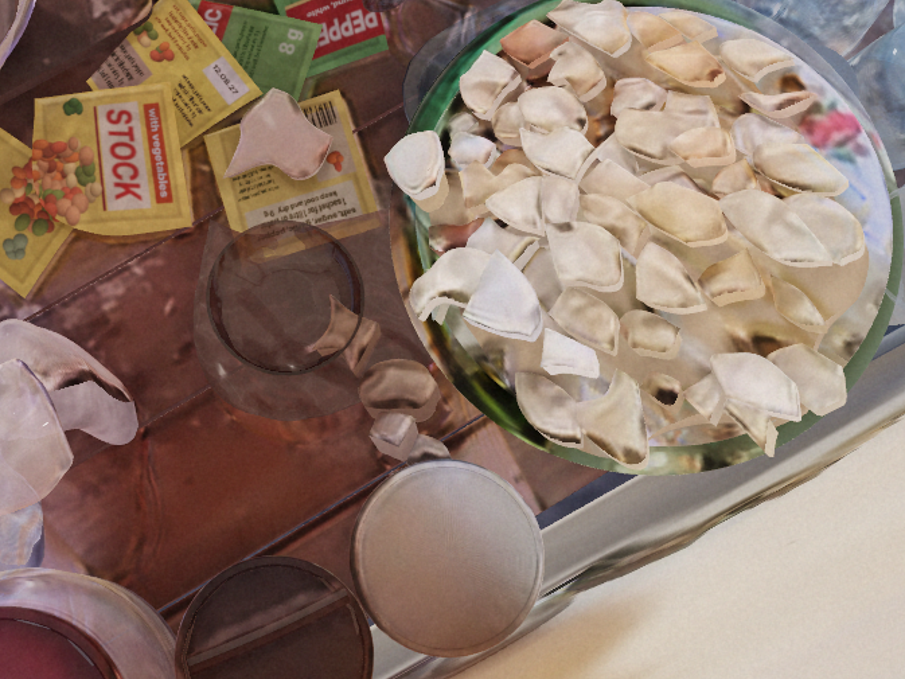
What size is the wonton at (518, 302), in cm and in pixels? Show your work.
Physical size ≈ 3.2 cm
Endpoints: (477, 283), (541, 314)
Apparent size = √((541 - 477)² + (314 - 283)²) = 71 px
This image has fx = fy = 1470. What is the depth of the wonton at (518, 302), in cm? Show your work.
Depth = focal length × physical size / apparent size = 1470 × 3.2 / 71 = 66.3 cm
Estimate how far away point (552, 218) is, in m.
0.675
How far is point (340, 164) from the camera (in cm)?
84.1
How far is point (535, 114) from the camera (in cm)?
71.3
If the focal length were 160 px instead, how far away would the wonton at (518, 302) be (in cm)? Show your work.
Depth = focal length × physical size / apparent size = 160 × 3.2 / 71 = 7.2 cm
